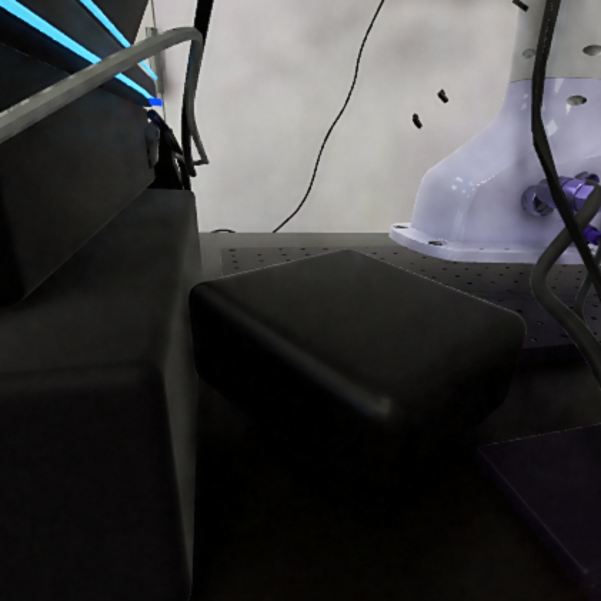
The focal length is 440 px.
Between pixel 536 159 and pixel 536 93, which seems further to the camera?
pixel 536 159

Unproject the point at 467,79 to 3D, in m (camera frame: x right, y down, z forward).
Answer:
(0.362, -0.456, 0.909)

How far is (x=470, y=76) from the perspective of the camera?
906 millimetres

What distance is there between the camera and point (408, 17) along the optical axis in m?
0.913

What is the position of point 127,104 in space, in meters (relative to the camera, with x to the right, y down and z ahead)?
(-0.108, -0.130, 0.342)

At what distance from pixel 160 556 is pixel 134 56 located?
0.141 meters

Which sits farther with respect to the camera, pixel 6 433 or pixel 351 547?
pixel 351 547

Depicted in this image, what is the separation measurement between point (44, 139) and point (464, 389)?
0.160 meters

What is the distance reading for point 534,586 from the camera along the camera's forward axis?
0.392 feet

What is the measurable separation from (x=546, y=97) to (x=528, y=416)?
27.8 cm

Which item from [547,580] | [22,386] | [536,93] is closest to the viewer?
[22,386]

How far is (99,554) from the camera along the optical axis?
0.368 ft

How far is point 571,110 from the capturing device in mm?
333

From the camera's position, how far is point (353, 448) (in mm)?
137

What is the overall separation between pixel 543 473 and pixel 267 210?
3.337ft

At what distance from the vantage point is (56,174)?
17.2cm

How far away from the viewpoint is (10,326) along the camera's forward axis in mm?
123

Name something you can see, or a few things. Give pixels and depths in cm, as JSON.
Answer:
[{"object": "small black box", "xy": [377, 397], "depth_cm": 12.7}]
